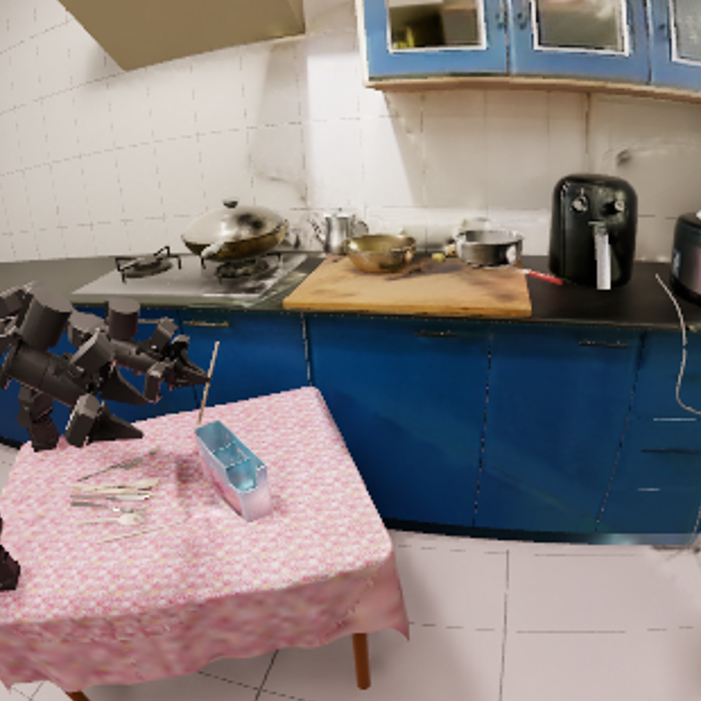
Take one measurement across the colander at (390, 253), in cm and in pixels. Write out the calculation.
Actual size ≈ 19.3 cm
Opposite edges: (346, 253), (415, 253)
Size in pixels = 415 - 346 = 69 px
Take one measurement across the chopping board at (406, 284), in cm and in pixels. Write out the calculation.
Actual size ≈ 60.8 cm
Opposite edges: (303, 280), (526, 289)
Size in pixels = sqrt((526 - 303)^2 + (289 - 280)^2) = 223 px
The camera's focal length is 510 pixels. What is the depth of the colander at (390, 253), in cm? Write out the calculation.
Depth = focal length * actual size / size in pixels = 510 * 19.3 / 69 = 142.7 cm
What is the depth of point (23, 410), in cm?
102.8
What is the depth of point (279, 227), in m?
1.510
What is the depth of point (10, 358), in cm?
57.7
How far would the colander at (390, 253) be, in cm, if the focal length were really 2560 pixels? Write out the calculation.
Depth = focal length * actual size / size in pixels = 2560 * 19.3 / 69 = 716.1 cm
